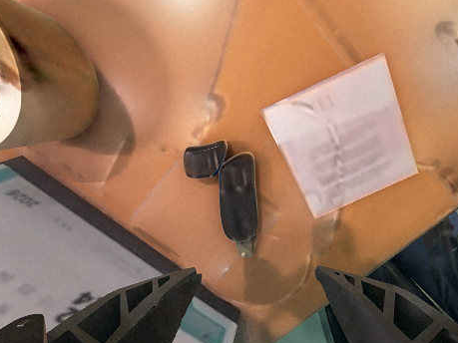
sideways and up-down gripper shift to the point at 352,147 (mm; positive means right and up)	[78, 73]
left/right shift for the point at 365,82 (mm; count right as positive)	81
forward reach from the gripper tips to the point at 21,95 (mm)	6
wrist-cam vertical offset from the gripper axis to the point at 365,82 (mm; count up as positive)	120
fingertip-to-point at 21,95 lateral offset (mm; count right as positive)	-123
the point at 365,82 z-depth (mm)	167
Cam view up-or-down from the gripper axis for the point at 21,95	up
